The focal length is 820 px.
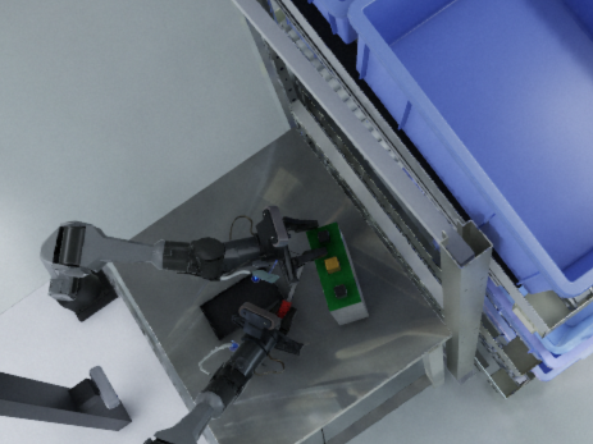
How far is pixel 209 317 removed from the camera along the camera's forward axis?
5.936 ft

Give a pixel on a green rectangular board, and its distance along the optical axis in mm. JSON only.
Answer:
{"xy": [341, 284], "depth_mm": 1592}

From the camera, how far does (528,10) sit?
128.0cm

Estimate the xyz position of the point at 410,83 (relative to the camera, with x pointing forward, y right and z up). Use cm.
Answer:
(107.5, 14.9, 18.1)

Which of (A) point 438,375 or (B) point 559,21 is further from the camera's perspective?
(A) point 438,375

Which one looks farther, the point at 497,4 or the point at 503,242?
the point at 497,4

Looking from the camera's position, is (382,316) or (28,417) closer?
(28,417)

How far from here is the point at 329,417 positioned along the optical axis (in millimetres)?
1704

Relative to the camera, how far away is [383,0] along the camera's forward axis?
3.665 ft

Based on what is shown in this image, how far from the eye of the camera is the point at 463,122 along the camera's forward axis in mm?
1258

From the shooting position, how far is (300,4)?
135.8 cm

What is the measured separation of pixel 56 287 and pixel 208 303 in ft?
1.073

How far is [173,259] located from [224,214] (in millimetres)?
374

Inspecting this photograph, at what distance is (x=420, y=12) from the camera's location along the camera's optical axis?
125.1cm

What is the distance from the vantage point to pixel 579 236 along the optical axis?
121.2cm

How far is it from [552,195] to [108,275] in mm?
1110

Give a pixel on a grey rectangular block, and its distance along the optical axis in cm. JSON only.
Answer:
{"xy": [356, 310], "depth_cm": 166.0}

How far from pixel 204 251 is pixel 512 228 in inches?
26.00

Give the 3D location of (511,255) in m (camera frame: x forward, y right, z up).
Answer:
(1.164, 0.305, -0.047)
